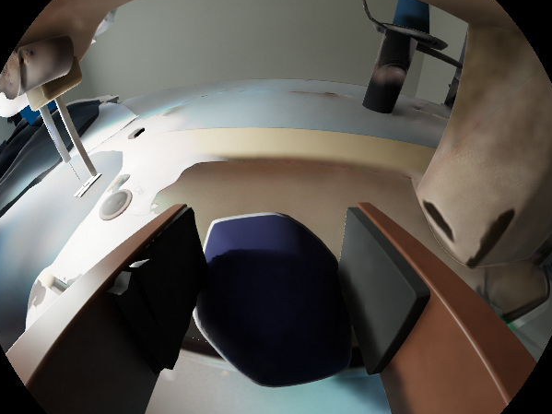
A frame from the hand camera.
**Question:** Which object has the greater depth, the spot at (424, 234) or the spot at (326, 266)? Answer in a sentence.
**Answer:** Of the spot at (424, 234) and the spot at (326, 266), the more distant from the viewpoint is the spot at (424, 234).

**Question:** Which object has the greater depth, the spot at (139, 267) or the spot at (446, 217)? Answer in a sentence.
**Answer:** Of the spot at (139, 267) and the spot at (446, 217), the more distant from the viewpoint is the spot at (446, 217).

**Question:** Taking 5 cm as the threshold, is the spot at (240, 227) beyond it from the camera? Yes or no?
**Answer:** Yes.

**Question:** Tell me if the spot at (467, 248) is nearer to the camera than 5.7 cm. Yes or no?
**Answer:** No.

